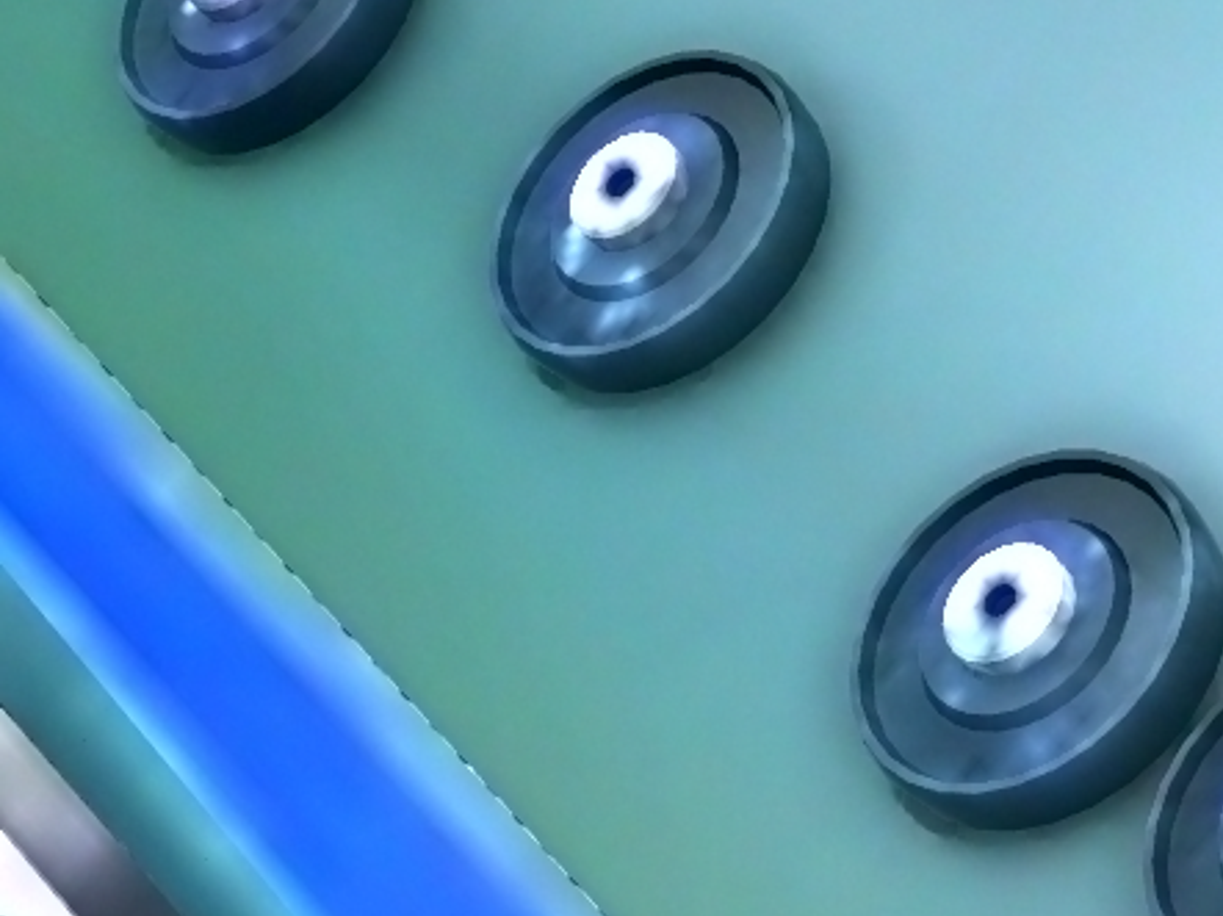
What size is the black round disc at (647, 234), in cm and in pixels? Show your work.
Physical size ~ 7.5 cm
Edges: (528, 354), (791, 91)
Size in the image = sqrt((791 - 528)**2 + (354 - 91)**2) = 372 px
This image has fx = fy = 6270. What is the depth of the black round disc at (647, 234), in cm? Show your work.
Depth = focal length * physical size / size in the image = 6270 * 7.5 / 372 = 126.4 cm
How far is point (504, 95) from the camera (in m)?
1.34
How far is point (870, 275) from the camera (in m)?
1.25
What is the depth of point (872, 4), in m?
1.29
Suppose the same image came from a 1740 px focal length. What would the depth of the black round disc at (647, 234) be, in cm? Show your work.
Depth = focal length * physical size / size in the image = 1740 * 7.5 / 372 = 35.1 cm
